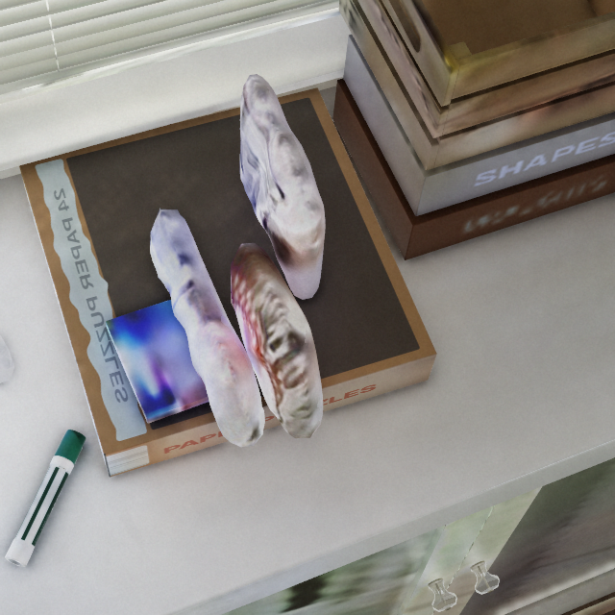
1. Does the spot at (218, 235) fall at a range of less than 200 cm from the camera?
yes
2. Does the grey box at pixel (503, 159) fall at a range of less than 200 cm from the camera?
yes
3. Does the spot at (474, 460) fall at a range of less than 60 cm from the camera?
no
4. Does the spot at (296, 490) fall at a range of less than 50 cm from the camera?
no
